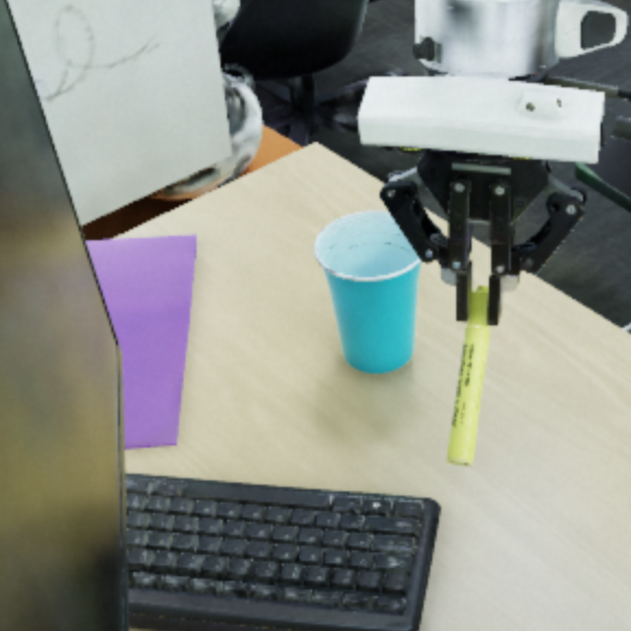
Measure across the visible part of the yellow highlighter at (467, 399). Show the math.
True size ~ 9.3 cm
Endpoints: (459, 464), (478, 325)
Apparent size = sqrt((478 - 459)**2 + (464 - 325)**2) = 140 px
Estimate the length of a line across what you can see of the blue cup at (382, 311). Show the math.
True size ~ 13.9 cm
Endpoints: (355, 214), (398, 368)
Apparent size = sqrt((398 - 355)**2 + (368 - 214)**2) = 160 px
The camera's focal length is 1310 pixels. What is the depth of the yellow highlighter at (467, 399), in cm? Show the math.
Distance from the camera = focal length * true size / apparent size = 1310 * 9.3 / 140 = 87.0 cm
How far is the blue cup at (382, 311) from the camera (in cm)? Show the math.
Distance from the camera = focal length * true size / apparent size = 1310 * 13.9 / 160 = 113.8 cm
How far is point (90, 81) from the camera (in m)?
1.449
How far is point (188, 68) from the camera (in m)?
1.536
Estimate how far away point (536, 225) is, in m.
2.606
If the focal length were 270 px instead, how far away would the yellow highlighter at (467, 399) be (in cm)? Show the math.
Distance from the camera = focal length * true size / apparent size = 270 * 9.3 / 140 = 17.9 cm
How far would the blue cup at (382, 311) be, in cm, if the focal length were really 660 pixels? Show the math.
Distance from the camera = focal length * true size / apparent size = 660 * 13.9 / 160 = 57.3 cm
